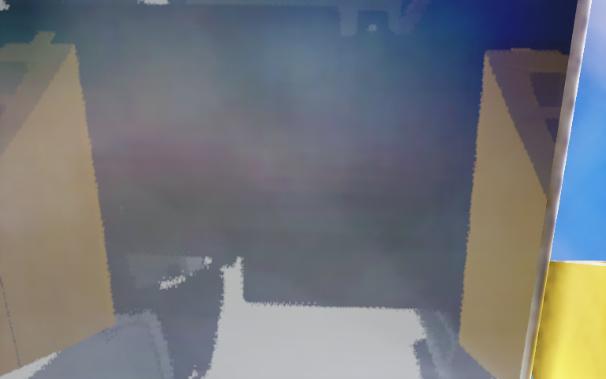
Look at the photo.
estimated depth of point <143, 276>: 69 mm
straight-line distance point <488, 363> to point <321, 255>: 25 mm
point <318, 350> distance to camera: 71 mm
